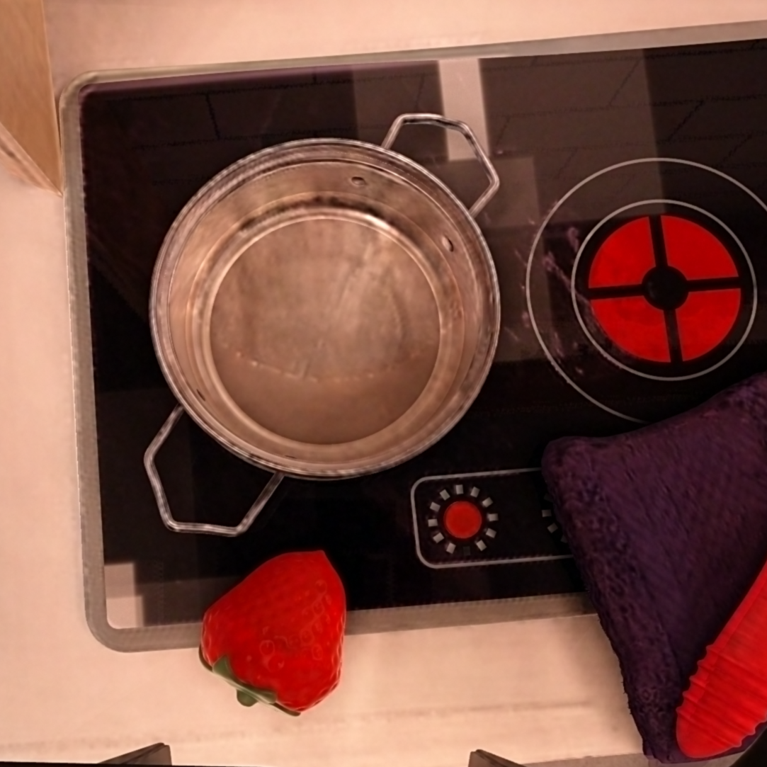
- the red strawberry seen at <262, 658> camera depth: 0.17 m
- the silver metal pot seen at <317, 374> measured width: 0.10 m
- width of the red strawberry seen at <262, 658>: 0.04 m
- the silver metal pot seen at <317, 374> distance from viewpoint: 0.22 m
